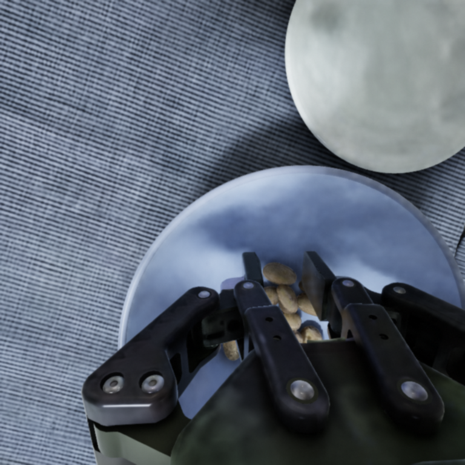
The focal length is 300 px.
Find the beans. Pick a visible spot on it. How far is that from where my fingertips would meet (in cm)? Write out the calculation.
Where the fingertips would meet: pixel (278, 266), depth ≈ 16.9 cm
Beans: pixel (280, 276), depth ≈ 18.0 cm
Ahead = object depth − fingertip depth = 18.0 − 16.9 = 1.1 cm
Right of the fingertips ≈ 0.3 cm
Down from the fingertips ≈ 0.7 cm
Distance = √(ahead² + right² + down²) = √(1.1² + 0.3² + 0.7²) = 1.3 cm
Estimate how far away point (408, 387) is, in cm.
6.7
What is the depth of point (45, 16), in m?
0.17
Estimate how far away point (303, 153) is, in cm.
19.1
